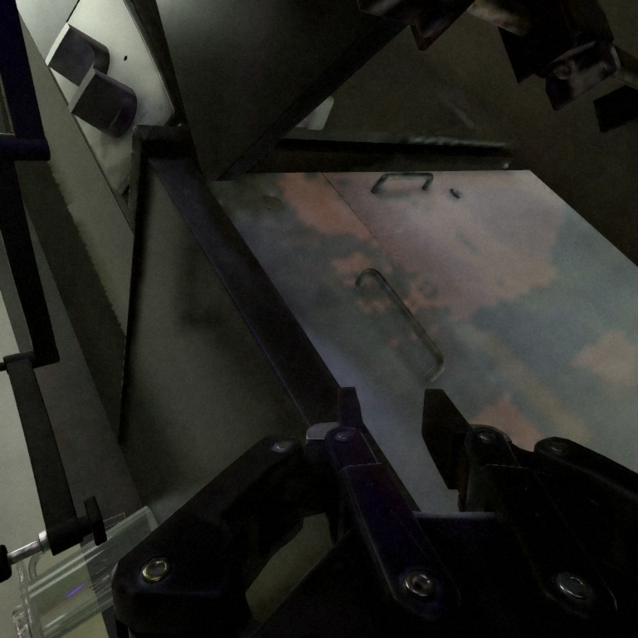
How far are the pincers' tips from the surface at (184, 490)? Measure in metres.
Answer:
approx 0.40 m
How far are the pincers' tips from the surface at (37, 404)? Measure in metres.
Answer:
approx 0.40 m
How far are the pincers' tips from the surface at (399, 220)? Measure in metres.
Answer:
approx 0.35 m
